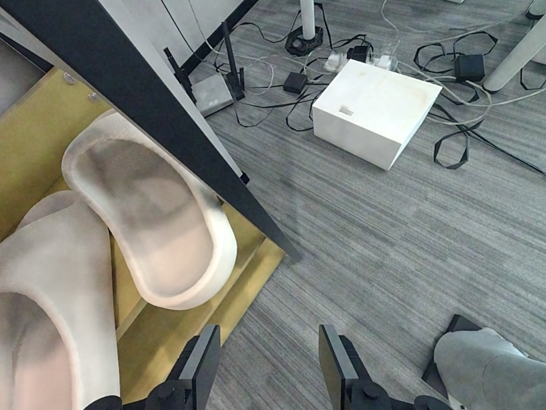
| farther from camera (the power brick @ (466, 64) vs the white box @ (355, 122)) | the power brick |
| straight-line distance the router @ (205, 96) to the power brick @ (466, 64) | 954 millimetres |
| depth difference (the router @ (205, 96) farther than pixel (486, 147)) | 291 millimetres |
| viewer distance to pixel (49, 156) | 291 millimetres |
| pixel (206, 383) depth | 96 millimetres |
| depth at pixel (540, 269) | 537 millimetres |
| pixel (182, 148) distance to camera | 134 millimetres |
